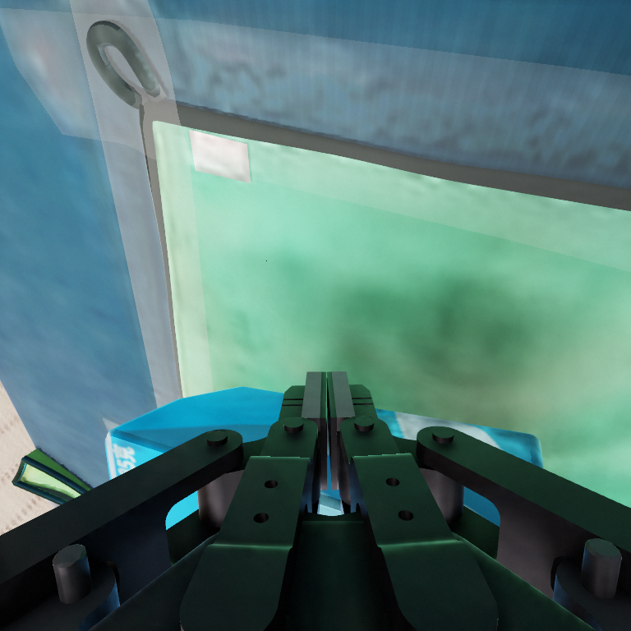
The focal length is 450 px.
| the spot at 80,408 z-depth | 38.0 centimeters |
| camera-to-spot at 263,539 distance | 6.8 centimeters |
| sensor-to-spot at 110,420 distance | 36.9 centimeters |
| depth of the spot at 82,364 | 33.6 centimeters |
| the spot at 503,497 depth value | 8.8 centimeters |
